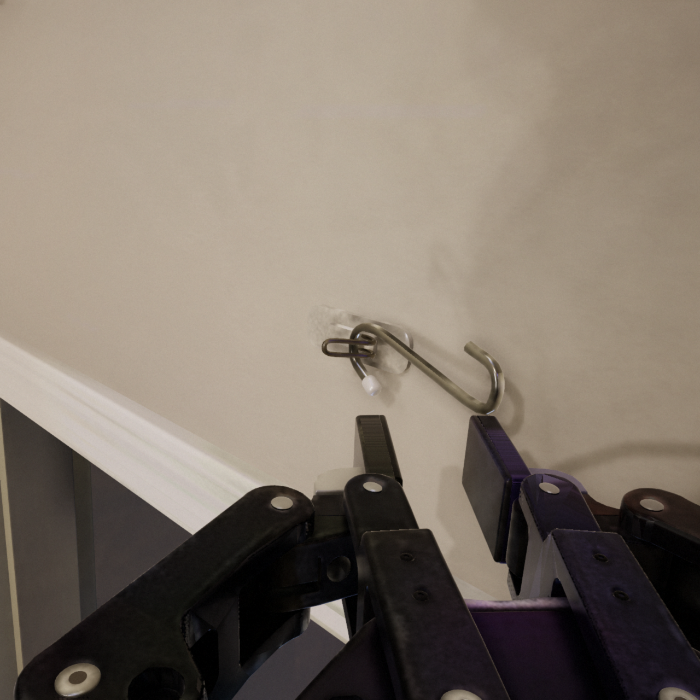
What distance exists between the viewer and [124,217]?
0.342 m

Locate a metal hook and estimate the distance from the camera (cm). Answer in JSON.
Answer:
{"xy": [418, 361], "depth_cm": 20.3}

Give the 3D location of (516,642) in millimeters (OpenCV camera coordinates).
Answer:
(24, 42, 88)

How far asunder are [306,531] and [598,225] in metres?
0.122

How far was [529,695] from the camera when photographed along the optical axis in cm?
8.0

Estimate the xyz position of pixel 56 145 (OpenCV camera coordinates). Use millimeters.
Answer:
(-180, -125, 380)

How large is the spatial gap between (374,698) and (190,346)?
0.260m

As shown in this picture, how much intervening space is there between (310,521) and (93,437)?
32.5 cm

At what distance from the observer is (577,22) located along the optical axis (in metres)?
0.173

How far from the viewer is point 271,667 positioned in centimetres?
169.1

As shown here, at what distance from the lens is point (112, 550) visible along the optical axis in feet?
3.940

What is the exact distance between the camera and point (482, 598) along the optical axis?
220mm

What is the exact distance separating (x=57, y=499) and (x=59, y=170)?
46.4 cm

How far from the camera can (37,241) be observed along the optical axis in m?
0.418

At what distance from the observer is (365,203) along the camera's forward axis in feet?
0.756

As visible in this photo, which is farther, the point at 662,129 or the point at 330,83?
the point at 330,83

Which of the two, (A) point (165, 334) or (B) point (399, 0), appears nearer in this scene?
(B) point (399, 0)

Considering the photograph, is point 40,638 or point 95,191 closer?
point 95,191
